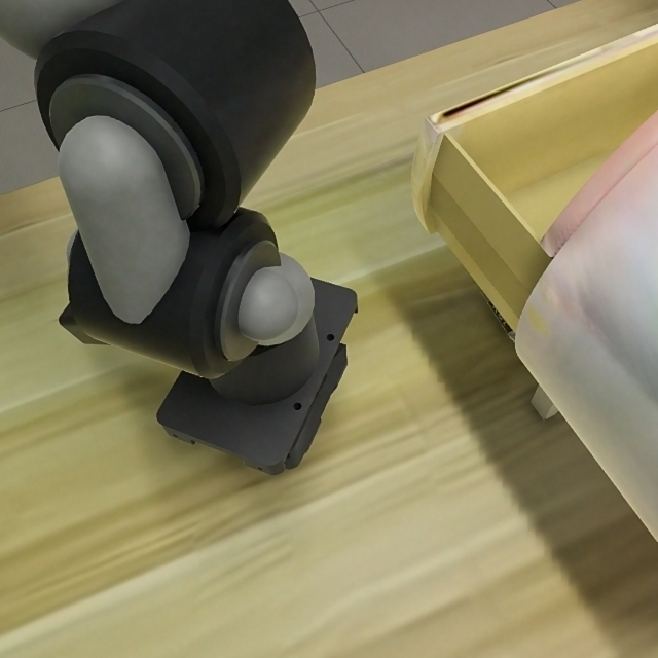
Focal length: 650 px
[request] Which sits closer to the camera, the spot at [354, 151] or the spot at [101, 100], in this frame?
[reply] the spot at [101, 100]
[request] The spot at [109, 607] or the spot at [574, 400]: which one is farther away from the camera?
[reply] the spot at [109, 607]
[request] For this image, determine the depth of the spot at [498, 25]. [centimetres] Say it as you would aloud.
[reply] one hundred eighty-one centimetres
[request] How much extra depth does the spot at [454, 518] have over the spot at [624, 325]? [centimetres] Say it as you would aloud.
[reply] fourteen centimetres
